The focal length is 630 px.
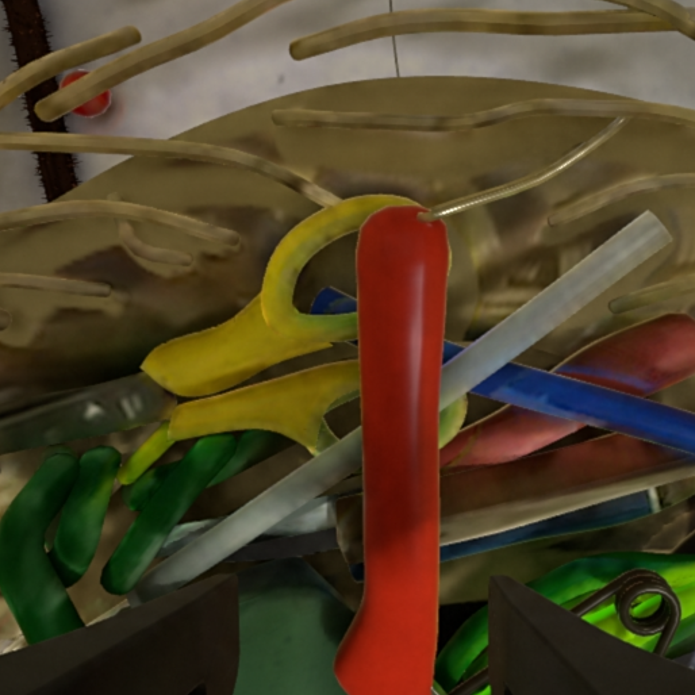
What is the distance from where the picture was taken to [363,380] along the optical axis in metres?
0.12

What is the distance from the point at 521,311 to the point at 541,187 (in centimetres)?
2.5

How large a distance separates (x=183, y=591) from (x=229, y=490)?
92 mm

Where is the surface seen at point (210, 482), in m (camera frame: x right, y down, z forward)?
(-0.031, 0.030, 0.153)

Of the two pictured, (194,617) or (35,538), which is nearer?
(194,617)

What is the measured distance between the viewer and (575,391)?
125mm

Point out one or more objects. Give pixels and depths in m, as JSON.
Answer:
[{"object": "yellow handled scissors", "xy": [184, 369], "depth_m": 0.133}, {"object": "translucent glue stick", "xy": [641, 248], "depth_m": 0.108}]

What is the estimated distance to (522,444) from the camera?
0.463 ft

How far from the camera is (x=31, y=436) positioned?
5.54 inches

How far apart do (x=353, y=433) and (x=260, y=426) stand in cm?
2.0

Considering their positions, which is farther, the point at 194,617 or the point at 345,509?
the point at 345,509

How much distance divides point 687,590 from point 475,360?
0.225 ft

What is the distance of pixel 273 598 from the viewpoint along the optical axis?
14.2cm

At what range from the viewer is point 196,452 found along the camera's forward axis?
5.94 inches

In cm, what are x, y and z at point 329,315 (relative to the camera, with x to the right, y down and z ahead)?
(-0.3, -0.7, 12.8)

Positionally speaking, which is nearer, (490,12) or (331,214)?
(490,12)

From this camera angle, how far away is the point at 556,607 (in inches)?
2.79

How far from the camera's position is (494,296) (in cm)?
14.1
